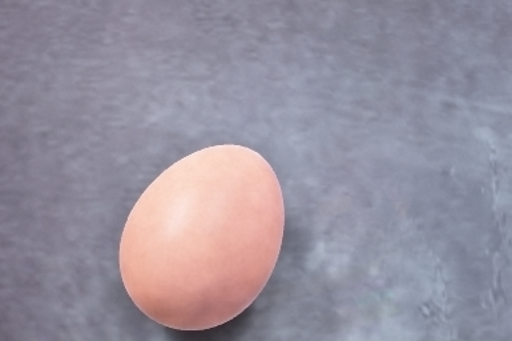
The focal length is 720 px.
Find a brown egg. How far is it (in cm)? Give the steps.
Pixel: (221, 203)
Edge pixels: (151, 318), (260, 154)
Apparent size = √((260 − 151)² + (318 − 154)²) = 197 px
Physical size ≈ 5.4 cm
Depth = focal length × physical size / apparent size = 720 × 5.4 / 197 = 19.7 cm
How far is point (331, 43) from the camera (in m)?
0.267
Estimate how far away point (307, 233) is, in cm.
23.6
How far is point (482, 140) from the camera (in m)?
0.266
